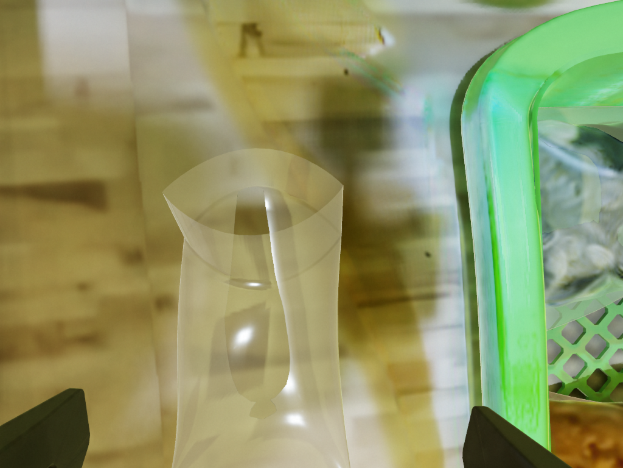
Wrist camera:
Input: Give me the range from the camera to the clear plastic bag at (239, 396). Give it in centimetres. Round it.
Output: 28 centimeters.
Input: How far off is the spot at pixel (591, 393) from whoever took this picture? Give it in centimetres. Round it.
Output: 36 centimeters.
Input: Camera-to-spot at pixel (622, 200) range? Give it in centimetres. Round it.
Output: 32 centimeters.
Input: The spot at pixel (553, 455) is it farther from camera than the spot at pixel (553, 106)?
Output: No.
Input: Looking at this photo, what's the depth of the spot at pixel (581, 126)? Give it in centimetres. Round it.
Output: 31 centimeters.
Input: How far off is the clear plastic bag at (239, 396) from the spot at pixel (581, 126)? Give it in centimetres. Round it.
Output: 25 centimeters.
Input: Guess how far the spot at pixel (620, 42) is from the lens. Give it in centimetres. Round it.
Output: 27 centimeters.
